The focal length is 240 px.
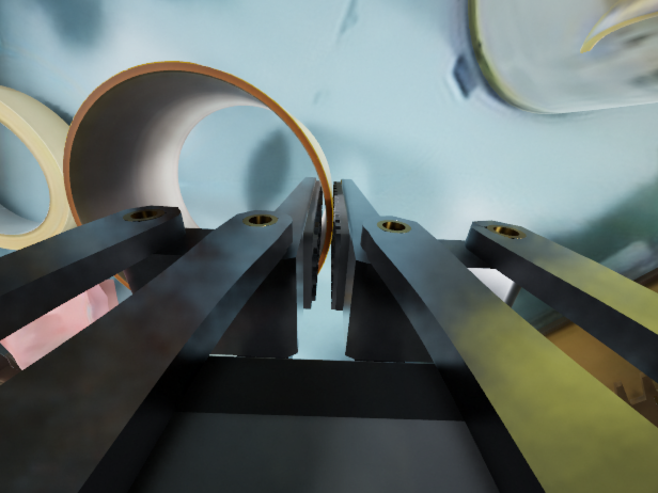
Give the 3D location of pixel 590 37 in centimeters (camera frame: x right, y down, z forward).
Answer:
(8.7, -6.9, 8.0)

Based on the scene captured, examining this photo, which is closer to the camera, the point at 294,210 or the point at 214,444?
the point at 214,444

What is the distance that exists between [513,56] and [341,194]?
0.116 m

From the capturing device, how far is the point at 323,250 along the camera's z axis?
8.6 centimetres

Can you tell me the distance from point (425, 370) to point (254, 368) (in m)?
0.016

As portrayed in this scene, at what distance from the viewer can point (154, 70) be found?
0.066 meters

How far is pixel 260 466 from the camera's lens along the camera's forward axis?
0.053 feet

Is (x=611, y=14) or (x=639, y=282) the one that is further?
(x=639, y=282)

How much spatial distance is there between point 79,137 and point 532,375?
0.114 meters

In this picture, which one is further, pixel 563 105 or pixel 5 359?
pixel 5 359

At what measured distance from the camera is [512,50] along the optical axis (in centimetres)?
11.4

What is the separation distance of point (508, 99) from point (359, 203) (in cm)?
14.3

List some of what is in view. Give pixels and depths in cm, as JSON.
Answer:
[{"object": "tape roll", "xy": [126, 129], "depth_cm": 8.7}]

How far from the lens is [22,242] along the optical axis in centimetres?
16.3

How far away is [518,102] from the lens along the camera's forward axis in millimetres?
141

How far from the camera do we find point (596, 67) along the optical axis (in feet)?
0.297

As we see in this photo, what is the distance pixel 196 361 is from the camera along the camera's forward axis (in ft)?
0.068

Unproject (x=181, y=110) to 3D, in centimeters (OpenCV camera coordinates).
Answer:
(-6.2, -5.7, 10.1)
